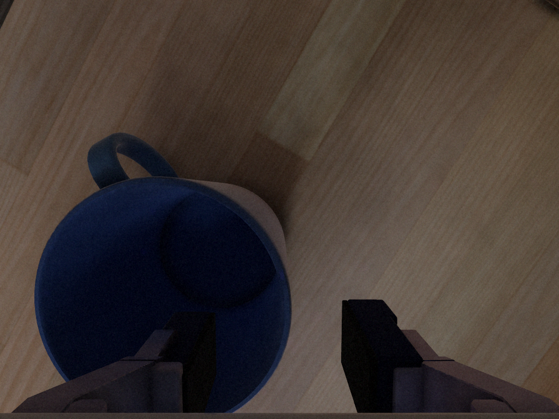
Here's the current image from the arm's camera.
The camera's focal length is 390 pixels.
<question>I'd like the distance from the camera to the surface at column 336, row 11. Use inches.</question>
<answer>About 8.4in from the camera.</answer>
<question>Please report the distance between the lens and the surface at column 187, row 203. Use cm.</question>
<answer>Close to 22.7cm.</answer>
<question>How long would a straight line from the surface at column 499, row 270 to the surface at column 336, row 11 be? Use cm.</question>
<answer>About 17.5cm apart.</answer>
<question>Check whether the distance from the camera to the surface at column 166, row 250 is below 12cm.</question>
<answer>No.</answer>
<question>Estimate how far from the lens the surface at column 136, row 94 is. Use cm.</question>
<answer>Depth: 22.5cm.</answer>
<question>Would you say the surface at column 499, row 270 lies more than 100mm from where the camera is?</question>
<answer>Yes.</answer>
